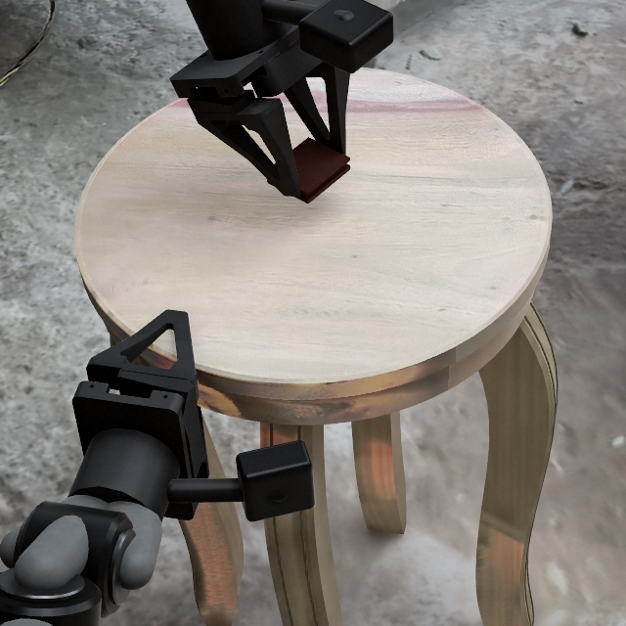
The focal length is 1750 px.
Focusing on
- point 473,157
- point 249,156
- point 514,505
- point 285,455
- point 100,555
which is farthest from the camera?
point 514,505

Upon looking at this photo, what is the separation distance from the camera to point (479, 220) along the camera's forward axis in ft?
3.766

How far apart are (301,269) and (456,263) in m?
0.099

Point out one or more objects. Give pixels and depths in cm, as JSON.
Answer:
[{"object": "electric cord", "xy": [32, 46], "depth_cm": 217.3}, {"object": "dark red square block", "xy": [317, 156], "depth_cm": 114.5}]

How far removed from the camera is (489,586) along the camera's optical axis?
1411mm

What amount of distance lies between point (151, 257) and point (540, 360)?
280mm

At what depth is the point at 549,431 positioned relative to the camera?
1261 millimetres

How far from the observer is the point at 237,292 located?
1111 mm

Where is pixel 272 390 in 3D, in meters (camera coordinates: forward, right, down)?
(1.062, -0.025, 0.047)

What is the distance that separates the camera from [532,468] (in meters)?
1.293

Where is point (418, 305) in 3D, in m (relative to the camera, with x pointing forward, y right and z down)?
(1.094, 0.066, -0.005)

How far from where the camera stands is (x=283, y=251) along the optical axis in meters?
1.136

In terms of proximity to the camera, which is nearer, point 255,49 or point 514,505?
point 255,49

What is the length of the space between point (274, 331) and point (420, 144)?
0.202 meters

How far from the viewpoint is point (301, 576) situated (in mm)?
1192

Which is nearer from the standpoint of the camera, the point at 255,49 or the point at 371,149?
the point at 255,49

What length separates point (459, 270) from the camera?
1.115 metres

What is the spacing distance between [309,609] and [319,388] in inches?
9.26
